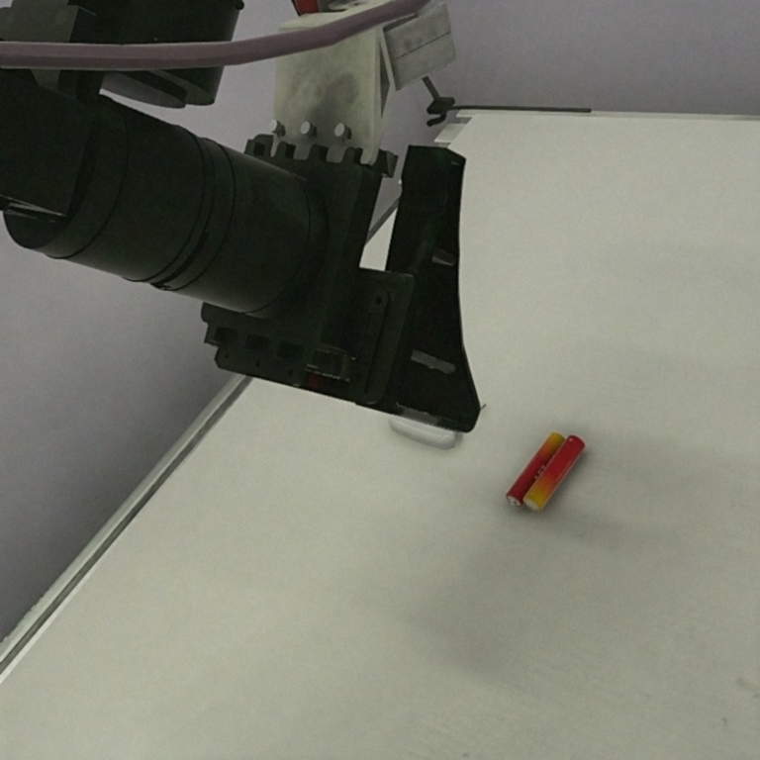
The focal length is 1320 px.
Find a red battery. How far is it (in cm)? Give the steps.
Position in the image: (542, 495)
Edge pixels: (529, 507), (579, 437)
Apparent size = sqrt((579 - 529)^2 + (507 - 437)^2) = 86 px
True size ≈ 4.4 cm
Distance from the camera = focal length * true size / apparent size = 1320 * 4.4 / 86 = 67.5 cm
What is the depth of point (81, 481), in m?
0.842
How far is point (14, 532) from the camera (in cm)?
81.3
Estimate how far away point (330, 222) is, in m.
0.496
